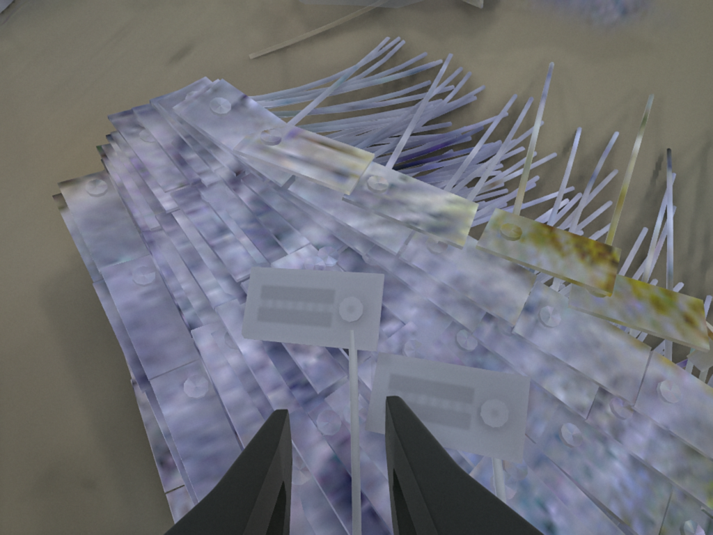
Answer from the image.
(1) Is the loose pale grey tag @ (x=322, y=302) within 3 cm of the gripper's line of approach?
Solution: Yes
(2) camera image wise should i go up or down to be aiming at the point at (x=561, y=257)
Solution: Up
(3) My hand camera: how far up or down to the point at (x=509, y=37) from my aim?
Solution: 7.3 cm up
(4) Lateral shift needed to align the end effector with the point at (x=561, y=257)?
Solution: 6.6 cm right
